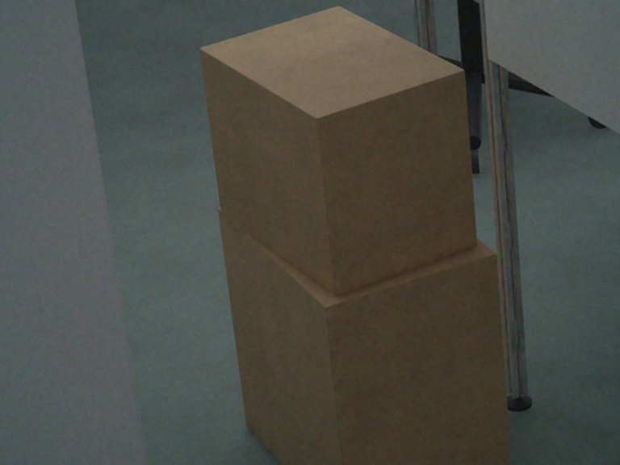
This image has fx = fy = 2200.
more remote of the spot at pixel (215, 85) and the spot at pixel (525, 181): the spot at pixel (525, 181)
the spot at pixel (45, 304)/the cartons located at (371, 340) farther from lens: the cartons located at (371, 340)
the spot at pixel (312, 167) camera depth: 3.50 metres
lens-to-spot at pixel (510, 376) distance: 4.06 metres
farther from camera (the spot at pixel (103, 388) vs the spot at pixel (467, 145)): the spot at pixel (467, 145)
